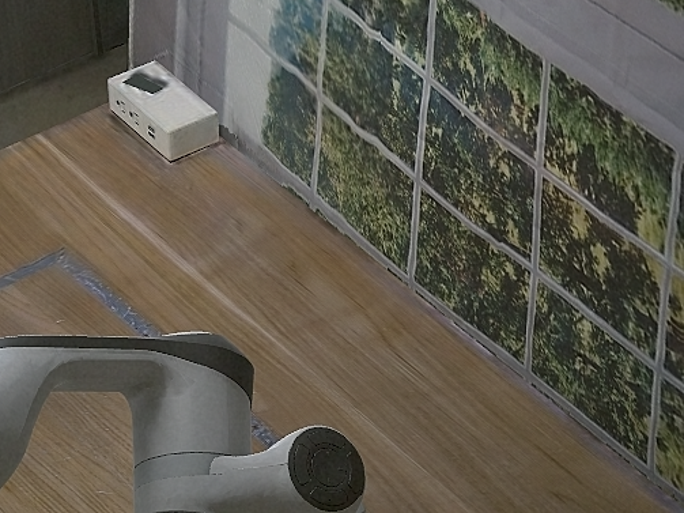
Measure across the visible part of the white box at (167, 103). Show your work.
Real span: about 8.1 cm
Edges: (140, 136), (184, 85)
Span in pixels = sqrt((184 - 140)^2 + (136 - 85)^2) = 67 px
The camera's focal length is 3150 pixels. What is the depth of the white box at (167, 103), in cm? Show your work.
Distance = focal length * real span / span in pixels = 3150 * 8.1 / 67 = 380.8 cm
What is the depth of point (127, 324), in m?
3.502
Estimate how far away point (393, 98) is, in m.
3.443
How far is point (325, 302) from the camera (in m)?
3.512
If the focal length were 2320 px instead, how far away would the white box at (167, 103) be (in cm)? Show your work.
Distance = focal length * real span / span in pixels = 2320 * 8.1 / 67 = 280.5 cm
